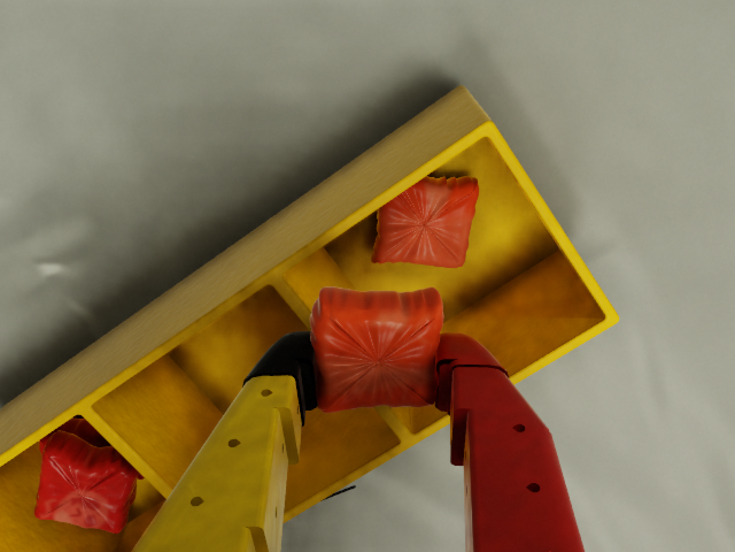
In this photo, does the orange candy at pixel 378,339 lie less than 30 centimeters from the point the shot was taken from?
Yes.

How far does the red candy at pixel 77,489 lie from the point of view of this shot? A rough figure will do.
18 centimeters.

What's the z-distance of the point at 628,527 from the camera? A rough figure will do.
22 centimeters.

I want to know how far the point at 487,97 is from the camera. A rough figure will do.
18 centimeters.

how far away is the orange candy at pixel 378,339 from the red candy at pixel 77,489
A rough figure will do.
9 centimeters.

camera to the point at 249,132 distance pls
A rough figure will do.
18 centimeters.

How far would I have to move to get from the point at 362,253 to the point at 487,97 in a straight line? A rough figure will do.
5 centimeters.

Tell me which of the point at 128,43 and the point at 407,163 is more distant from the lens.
The point at 128,43.

